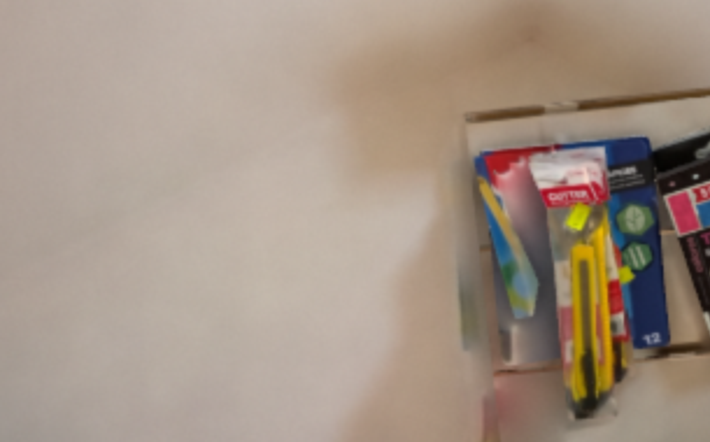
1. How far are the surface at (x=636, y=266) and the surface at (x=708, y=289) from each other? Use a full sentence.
Measured point to point, the surface at (x=636, y=266) and the surface at (x=708, y=289) are 0.06 metres apart.
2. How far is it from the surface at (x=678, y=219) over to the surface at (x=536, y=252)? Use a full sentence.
The direct distance between the surface at (x=678, y=219) and the surface at (x=536, y=252) works out to 0.11 metres.
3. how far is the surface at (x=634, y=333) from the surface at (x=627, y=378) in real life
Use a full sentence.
The surface at (x=627, y=378) and the surface at (x=634, y=333) are 0.04 metres apart.
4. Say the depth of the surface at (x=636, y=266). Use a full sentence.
By my estimate, the surface at (x=636, y=266) is 1.63 metres from the camera.
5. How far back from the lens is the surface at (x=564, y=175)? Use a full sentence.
The surface at (x=564, y=175) has a depth from the camera of 1.57 metres.
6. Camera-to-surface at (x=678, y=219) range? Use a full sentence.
The estimated depth of the surface at (x=678, y=219) from the camera is 1.61 metres.
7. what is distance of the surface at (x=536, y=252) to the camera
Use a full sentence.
From the viewpoint of this photo, the surface at (x=536, y=252) is 1.63 metres away.
